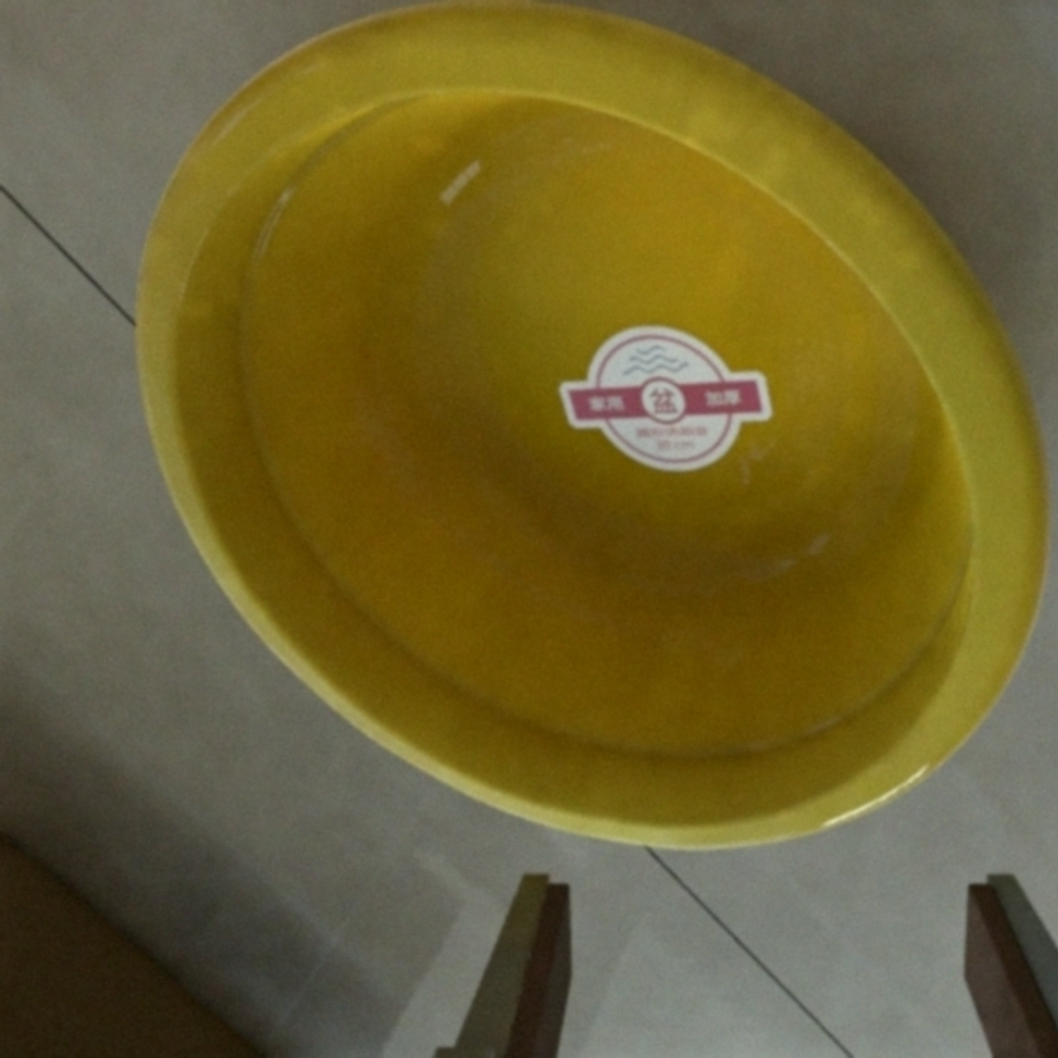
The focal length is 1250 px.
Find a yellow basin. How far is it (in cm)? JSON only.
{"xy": [625, 517], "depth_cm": 53.5}
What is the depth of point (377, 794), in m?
0.705
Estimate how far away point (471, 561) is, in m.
0.523
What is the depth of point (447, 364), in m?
0.511
